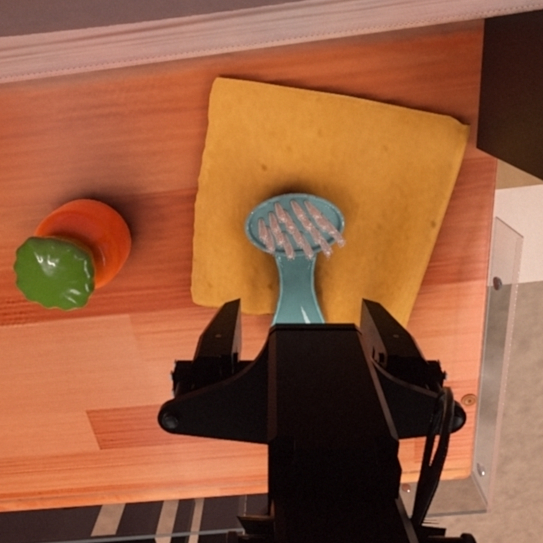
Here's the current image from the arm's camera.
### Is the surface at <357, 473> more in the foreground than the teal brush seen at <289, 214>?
yes

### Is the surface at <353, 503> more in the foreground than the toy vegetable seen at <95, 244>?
yes

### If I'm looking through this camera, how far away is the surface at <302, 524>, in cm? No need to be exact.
Estimated at 9cm.

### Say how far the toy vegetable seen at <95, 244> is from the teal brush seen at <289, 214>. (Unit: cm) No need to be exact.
Somewhere around 8cm.

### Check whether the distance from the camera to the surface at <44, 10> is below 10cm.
yes

